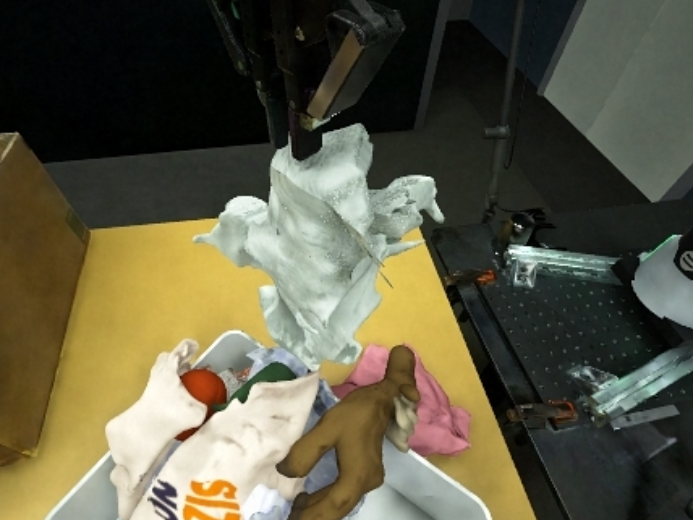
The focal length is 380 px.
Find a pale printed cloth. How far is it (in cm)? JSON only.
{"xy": [196, 498], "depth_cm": 38.6}
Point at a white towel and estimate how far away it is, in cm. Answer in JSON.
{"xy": [327, 294], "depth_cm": 31.8}
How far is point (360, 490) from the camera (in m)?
0.386
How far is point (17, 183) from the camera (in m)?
0.634
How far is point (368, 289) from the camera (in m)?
0.372
